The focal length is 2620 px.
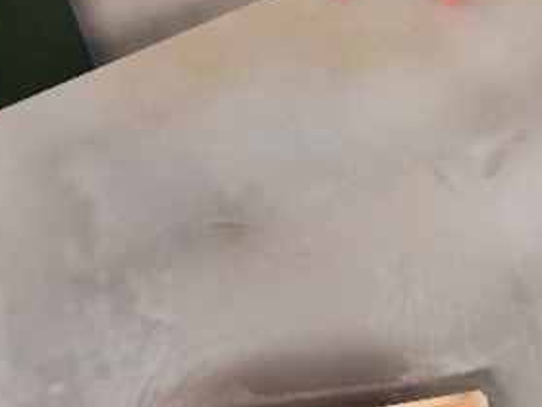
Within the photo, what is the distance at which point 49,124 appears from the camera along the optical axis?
1.34 meters

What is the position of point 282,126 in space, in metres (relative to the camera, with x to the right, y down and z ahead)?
(0.006, -0.039, 1.319)

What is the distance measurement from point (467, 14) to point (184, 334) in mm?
216

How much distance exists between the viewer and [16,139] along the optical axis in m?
1.34

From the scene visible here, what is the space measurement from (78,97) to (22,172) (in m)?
0.05

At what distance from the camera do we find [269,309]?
129.5 cm

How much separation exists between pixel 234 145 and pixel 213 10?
2.048 ft

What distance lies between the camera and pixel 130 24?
1940 mm

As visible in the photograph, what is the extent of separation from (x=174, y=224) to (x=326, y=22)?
0.425 ft

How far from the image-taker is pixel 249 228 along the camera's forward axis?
4.289 ft

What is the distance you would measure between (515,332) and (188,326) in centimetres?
16.2

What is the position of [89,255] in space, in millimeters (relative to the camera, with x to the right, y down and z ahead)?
(-91, 26, 1315)

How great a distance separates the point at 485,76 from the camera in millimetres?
1311

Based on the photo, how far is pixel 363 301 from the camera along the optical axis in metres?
1.29

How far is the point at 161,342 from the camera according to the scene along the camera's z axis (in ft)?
4.26

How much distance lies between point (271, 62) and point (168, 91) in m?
0.05

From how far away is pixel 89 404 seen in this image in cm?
129.5

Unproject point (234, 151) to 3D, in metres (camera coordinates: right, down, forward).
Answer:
(-0.018, -0.026, 1.319)
